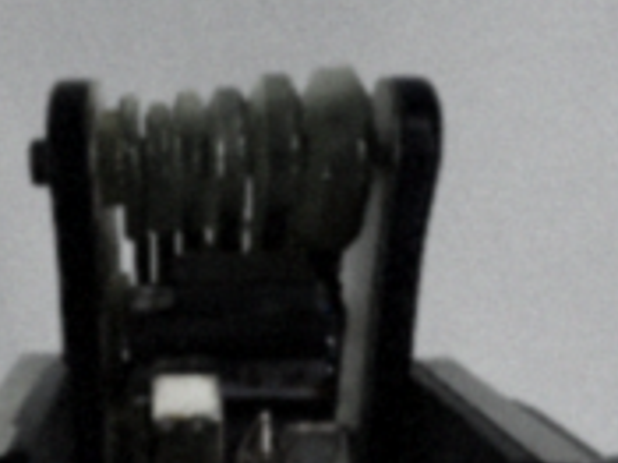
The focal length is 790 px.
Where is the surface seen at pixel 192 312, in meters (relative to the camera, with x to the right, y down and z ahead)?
(-0.013, 0.009, 0.083)

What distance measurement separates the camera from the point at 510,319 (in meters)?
0.274

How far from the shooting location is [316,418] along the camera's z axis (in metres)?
0.096

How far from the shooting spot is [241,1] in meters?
0.236

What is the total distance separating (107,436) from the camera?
0.089 meters

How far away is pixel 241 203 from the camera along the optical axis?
0.088 m

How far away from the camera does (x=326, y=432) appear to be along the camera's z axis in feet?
0.253

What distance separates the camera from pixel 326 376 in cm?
8.5

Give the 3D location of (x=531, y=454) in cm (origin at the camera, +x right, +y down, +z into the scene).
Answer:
(1.8, 1.9, 6.9)

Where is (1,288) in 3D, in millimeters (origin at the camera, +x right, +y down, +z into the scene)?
(-100, 18, 242)

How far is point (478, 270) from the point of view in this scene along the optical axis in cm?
26.8

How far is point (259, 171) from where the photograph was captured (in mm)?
85
